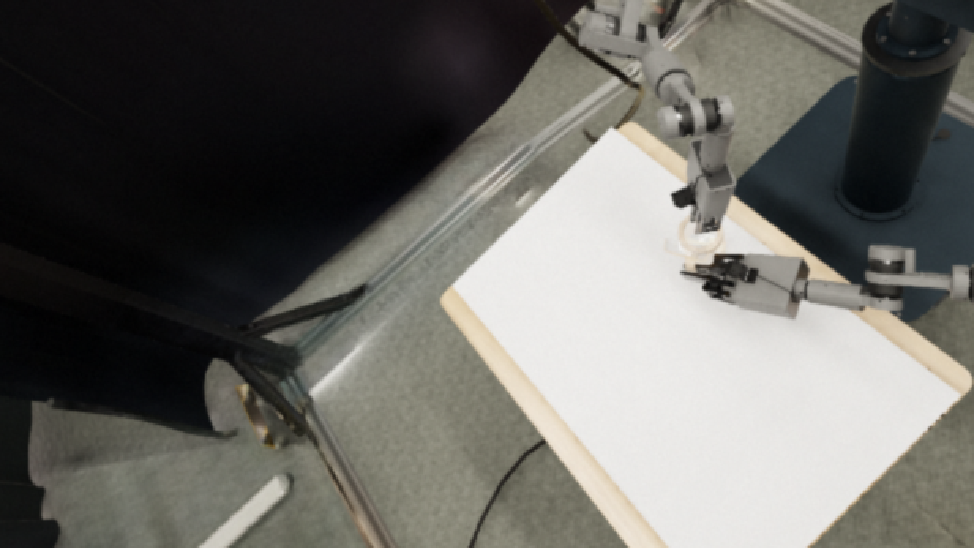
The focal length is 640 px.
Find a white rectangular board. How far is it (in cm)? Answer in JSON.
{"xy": [619, 343], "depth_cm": 124.5}
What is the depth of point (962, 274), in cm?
89.6
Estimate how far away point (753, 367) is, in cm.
113.9
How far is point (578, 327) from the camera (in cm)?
129.0
